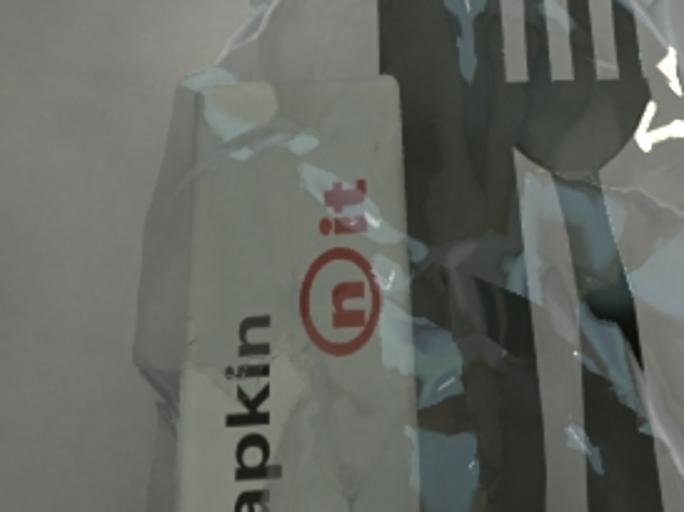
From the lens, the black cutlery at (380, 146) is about 0.10m away.
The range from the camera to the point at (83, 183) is 0.17m.
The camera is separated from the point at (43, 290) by 0.16m.
